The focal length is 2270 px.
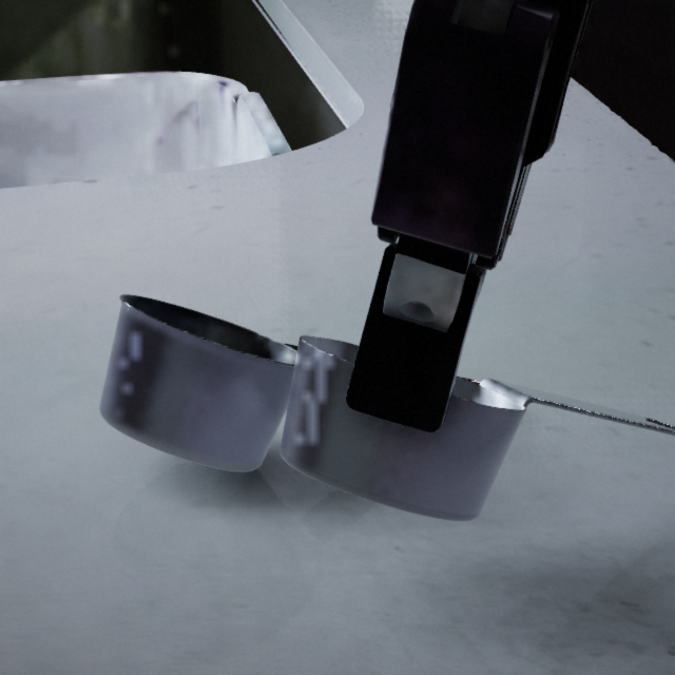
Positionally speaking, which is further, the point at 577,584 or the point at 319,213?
the point at 319,213

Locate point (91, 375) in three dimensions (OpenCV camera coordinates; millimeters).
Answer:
(-75, 12, 692)

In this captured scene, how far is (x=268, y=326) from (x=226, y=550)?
168 mm

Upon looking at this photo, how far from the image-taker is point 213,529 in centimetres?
58.1

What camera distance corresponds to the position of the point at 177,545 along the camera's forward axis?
57.3 cm

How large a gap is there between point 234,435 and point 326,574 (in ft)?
0.183

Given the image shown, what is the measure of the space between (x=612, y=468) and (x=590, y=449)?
0.014 m

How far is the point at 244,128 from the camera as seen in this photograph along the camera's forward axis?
111.9 centimetres

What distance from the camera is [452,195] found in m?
0.456

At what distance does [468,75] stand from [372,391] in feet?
0.297

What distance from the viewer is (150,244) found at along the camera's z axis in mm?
818

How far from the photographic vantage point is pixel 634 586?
53.8 centimetres

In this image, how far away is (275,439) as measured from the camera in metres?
0.637

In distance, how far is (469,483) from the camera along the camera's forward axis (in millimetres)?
513

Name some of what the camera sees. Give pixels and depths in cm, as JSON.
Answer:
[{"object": "metal measuring cup", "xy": [230, 383], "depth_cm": 58.6}]

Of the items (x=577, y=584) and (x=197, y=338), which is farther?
(x=197, y=338)

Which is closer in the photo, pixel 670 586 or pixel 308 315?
pixel 670 586

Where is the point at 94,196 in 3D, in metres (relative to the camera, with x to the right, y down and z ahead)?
(-0.094, -0.055, 0.881)
